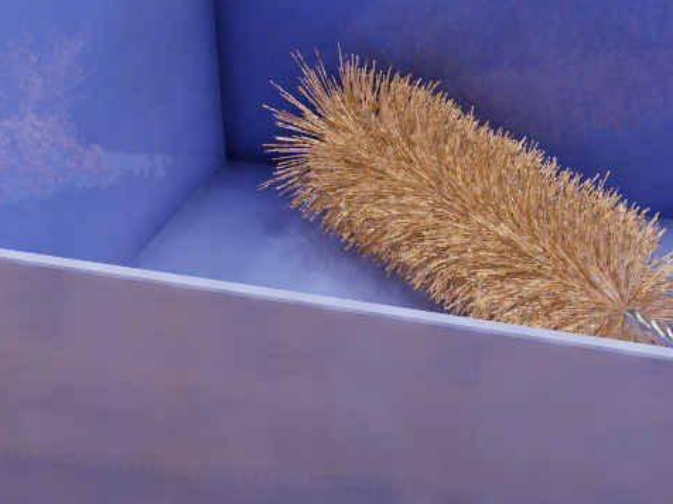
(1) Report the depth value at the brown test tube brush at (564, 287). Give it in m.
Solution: 0.483 m
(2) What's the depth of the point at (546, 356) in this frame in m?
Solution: 0.364 m
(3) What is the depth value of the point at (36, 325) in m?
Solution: 0.390 m
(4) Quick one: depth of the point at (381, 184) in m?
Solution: 0.515 m
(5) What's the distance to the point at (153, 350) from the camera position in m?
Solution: 0.385 m
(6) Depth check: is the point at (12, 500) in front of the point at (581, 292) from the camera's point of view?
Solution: Yes
